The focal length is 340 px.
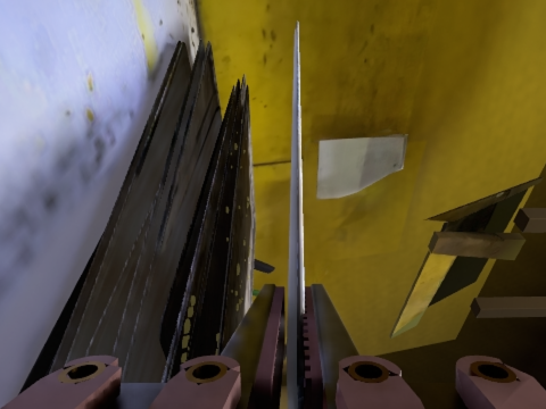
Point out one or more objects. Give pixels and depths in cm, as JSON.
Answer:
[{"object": "stained baking tray", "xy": [243, 243], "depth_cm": 47.7}]

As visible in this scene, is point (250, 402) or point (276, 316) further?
point (276, 316)

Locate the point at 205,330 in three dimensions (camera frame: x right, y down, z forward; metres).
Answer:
(-0.047, 0.088, 0.245)

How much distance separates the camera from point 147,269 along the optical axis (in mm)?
233

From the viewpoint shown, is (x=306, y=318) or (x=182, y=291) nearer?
(x=306, y=318)

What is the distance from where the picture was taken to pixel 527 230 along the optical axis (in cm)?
53.1

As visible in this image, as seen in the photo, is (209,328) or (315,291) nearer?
(315,291)

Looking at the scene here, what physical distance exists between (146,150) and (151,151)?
0.075ft

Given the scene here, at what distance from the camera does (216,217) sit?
269mm

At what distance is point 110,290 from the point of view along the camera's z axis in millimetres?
230

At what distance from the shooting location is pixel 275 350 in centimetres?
7.0

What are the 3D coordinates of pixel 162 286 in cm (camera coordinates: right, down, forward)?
(-7.6, 5.7, 24.5)

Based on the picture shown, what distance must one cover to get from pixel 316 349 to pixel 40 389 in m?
0.046

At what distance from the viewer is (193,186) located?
1.106ft

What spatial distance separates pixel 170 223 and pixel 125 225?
0.030 metres

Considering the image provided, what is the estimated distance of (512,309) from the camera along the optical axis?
0.653 meters

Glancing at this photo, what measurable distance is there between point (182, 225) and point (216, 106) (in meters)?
0.215

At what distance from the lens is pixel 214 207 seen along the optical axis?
0.313 metres
